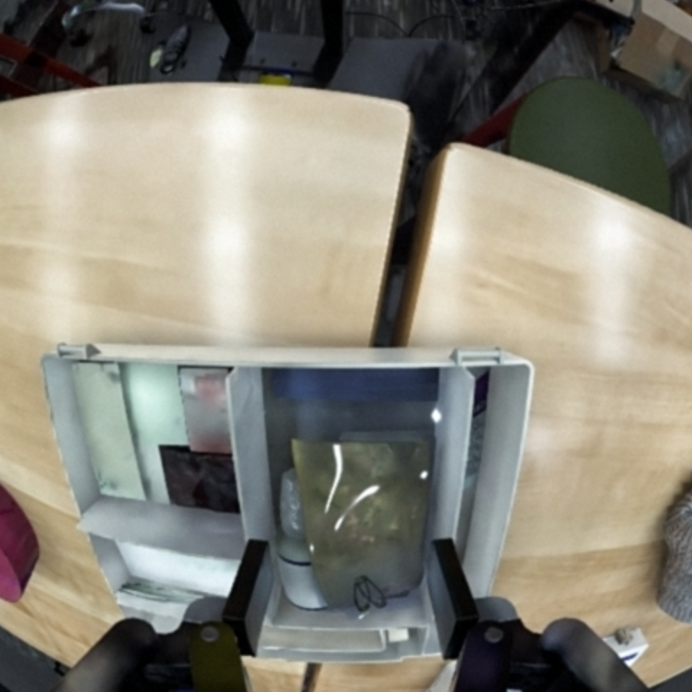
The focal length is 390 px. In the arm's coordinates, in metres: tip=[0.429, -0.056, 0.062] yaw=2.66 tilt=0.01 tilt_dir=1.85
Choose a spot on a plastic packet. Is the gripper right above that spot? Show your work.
Plastic packet: at (359, 457)
Going straight down, the gripper lands at: (350, 490)
Error right in the picture: about 0.005 m
Error up in the picture: about 0.015 m
Picture right, in the arm's axes = (cos(yaw), sin(yaw)) = (cos(2.66), sin(2.66)) = (-0.886, 0.463)
Picture up, in the arm's axes = (-sin(yaw), cos(yaw)) = (-0.463, -0.886)
Move = error right * picture right + error up * picture up = 0.005 * (-0.886, 0.463) + 0.015 * (-0.463, -0.886) = (-0.011, -0.011) m
Target = tip + move = (0.429, -0.056) + (-0.011, -0.011) = (0.418, -0.067) m
Length of the move = sqrt((-0.011)^2 + (-0.011)^2) = 0.016 m
Lined up (within 0.02 m)? 0.016 < 0.02, so yes
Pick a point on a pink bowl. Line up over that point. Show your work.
Pink bowl: at (0, 528)
Going straight down, the gripper lands at: (350, 490)
Error right in the picture: about -0.251 m
Error up in the picture: about -0.076 m
Picture right, in the arm's axes = (cos(yaw), sin(yaw)) = (cos(2.66), sin(2.66)) = (-0.886, 0.463)
Picture up, in the arm's axes = (-sin(yaw), cos(yaw)) = (-0.463, -0.886)
Move = error right * picture right + error up * picture up = -0.251 * (-0.886, 0.463) + (-0.076) * (-0.463, -0.886) = (0.258, -0.049) m
Target = tip + move = (0.429, -0.056) + (0.258, -0.049) = (0.687, -0.105) m
Length of the move = sqrt(0.258^2 + (-0.049)^2) = 0.263 m
Lined up to begin with (within 0.02 m)? 0.263 >= 0.02, so no
